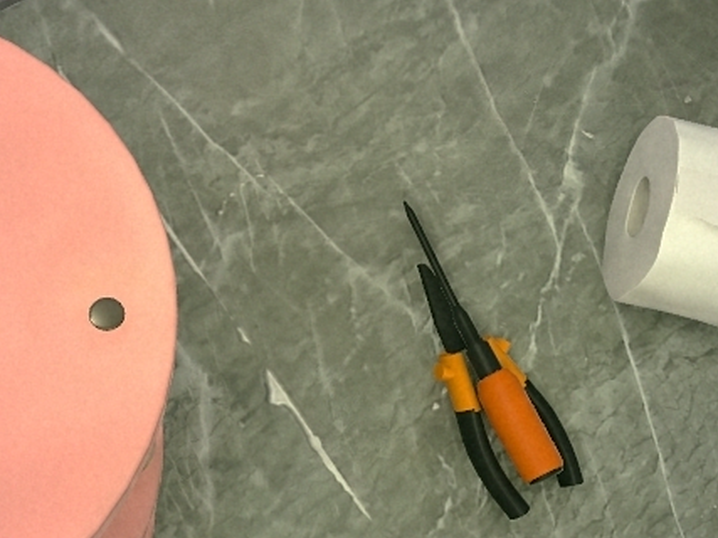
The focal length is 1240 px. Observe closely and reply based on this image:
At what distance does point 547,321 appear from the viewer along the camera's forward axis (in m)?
0.732

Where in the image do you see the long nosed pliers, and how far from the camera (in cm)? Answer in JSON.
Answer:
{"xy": [463, 407], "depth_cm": 69.2}

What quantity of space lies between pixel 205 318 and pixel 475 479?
176 mm

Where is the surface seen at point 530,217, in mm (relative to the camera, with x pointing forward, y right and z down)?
(753, 105, -31)

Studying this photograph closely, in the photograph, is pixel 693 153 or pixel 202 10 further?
pixel 202 10

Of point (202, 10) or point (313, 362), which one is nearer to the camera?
point (313, 362)

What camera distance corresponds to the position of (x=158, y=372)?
317 mm

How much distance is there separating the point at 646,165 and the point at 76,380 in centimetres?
46.8

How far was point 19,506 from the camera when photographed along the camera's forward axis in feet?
0.984

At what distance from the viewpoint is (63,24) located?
29.18 inches

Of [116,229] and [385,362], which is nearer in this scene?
[116,229]

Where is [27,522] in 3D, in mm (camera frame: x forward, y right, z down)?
(299, -79, 61)

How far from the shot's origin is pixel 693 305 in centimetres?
68.4

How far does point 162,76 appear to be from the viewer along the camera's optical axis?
2.432ft

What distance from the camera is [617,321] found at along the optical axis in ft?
2.428

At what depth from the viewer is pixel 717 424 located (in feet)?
2.393

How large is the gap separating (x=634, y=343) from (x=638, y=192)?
0.091 metres

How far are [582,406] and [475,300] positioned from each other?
0.288 feet
